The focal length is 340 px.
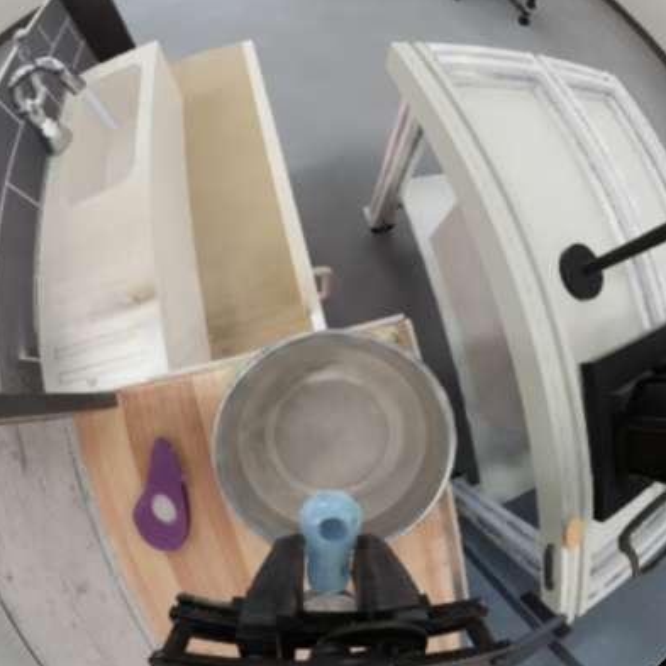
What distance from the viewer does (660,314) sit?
240 mm

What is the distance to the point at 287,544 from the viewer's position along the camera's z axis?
0.11 m

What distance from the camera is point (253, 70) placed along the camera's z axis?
0.33 m

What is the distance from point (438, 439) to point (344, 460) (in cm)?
6.0

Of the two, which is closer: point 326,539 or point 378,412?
point 326,539

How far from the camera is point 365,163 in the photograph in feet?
2.62

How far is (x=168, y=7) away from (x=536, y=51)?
5.667 feet

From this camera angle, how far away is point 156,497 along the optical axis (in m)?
0.19

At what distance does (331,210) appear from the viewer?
2.550 feet

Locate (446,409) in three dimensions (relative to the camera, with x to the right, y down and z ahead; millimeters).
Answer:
(55, 37, 154)

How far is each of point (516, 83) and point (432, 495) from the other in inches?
18.27

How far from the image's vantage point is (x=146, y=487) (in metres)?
0.19

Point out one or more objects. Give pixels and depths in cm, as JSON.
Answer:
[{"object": "open wooden drawer", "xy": [304, 268], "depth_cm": 29.8}]

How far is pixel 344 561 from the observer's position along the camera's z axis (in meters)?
0.11

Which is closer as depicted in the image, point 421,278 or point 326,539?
point 326,539

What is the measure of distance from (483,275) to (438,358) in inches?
13.55

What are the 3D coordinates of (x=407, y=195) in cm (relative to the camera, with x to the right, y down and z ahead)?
(14.3, -25.8, 58.9)

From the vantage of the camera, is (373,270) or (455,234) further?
(373,270)
